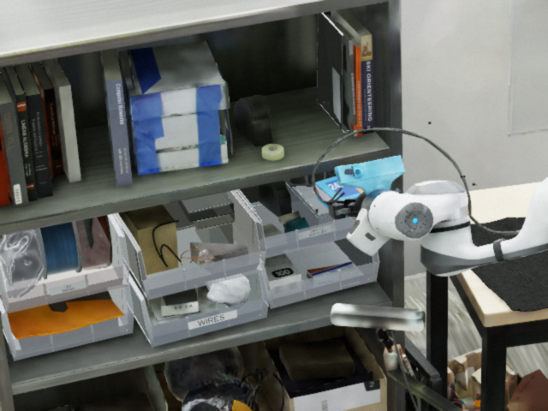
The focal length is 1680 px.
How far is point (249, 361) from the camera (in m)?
4.150
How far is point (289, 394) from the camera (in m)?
3.924
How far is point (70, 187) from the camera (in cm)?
347.3
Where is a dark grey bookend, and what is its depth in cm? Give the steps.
Pixel: (332, 41)
Edge pixels: (327, 17), (333, 120)
Apparent size = √((333 − 327)² + (120 − 17)²) = 103 px
Real size ≈ 23.0 cm
Distance = focal length × real size / apparent size = 1680 × 23.0 / 103 = 375.1 cm
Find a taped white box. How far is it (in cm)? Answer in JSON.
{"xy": [161, 106], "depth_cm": 345.2}
